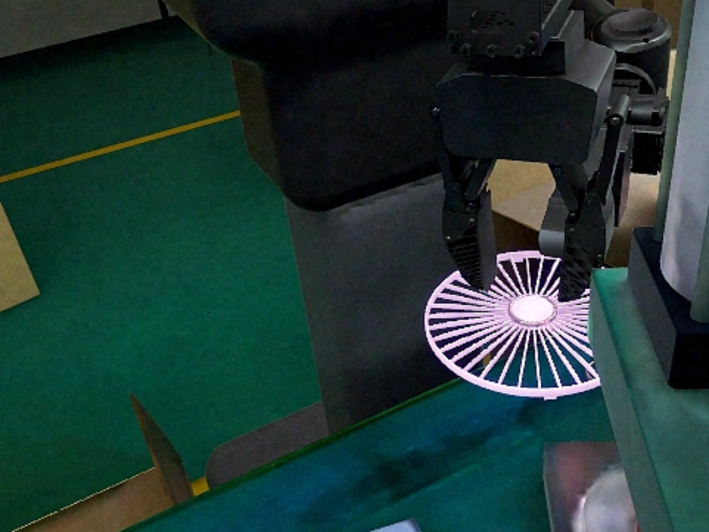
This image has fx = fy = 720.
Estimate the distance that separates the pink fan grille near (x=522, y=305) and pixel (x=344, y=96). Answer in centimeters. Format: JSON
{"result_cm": 23.2}
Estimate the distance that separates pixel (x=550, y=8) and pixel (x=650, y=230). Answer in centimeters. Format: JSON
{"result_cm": 11.2}
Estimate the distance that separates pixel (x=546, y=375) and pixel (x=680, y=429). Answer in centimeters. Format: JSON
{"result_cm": 28.3}
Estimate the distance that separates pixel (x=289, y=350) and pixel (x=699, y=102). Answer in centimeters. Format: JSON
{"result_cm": 160.2}
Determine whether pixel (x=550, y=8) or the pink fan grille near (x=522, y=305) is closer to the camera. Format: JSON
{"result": "pixel (x=550, y=8)"}
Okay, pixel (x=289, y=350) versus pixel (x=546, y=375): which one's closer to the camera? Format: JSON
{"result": "pixel (x=546, y=375)"}
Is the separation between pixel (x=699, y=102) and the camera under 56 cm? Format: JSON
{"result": true}
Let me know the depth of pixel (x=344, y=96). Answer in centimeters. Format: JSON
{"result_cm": 58.4}
